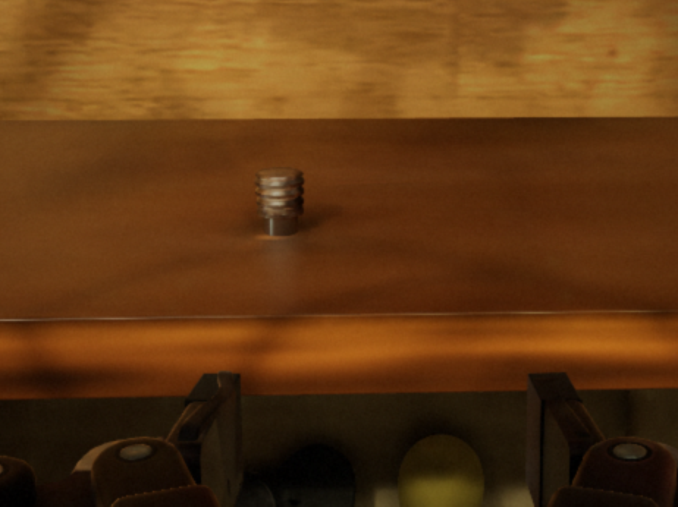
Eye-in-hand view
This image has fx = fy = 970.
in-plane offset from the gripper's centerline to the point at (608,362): right by 4.9cm, up by 0.1cm
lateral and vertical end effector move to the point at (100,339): left by 5.9cm, up by 0.8cm
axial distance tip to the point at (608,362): 3.0cm
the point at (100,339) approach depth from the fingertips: 2.4cm
